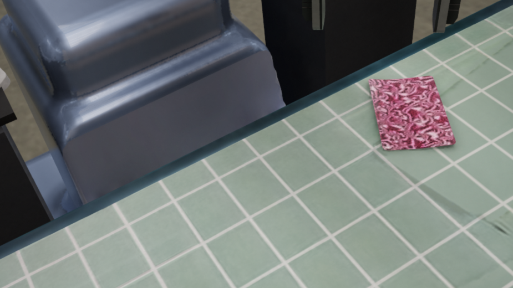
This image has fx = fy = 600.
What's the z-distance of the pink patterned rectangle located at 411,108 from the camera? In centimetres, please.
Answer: 50.3 centimetres
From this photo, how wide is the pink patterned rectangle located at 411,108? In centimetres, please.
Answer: 5.7 centimetres
